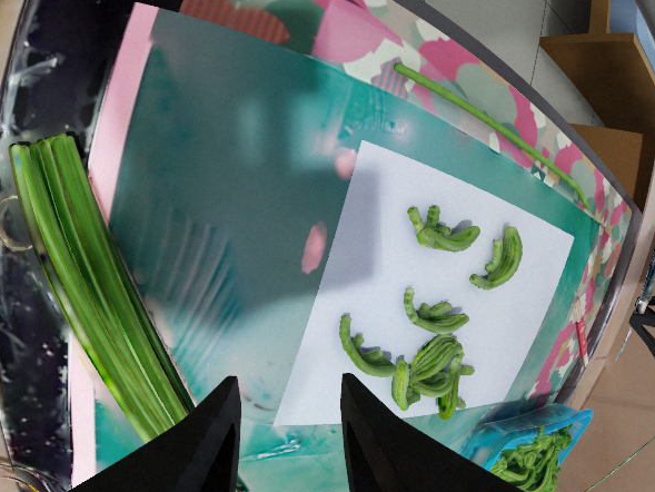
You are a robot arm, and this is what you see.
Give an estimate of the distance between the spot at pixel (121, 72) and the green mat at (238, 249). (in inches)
4.6

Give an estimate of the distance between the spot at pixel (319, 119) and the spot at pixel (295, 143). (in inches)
0.8

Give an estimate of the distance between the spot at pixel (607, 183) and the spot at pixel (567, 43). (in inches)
47.2

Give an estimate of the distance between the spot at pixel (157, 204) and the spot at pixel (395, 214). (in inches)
5.8

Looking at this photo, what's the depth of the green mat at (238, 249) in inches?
8.2

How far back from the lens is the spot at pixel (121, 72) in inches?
6.1

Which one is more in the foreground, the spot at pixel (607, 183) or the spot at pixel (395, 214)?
spot at pixel (395, 214)

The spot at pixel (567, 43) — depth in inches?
44.6

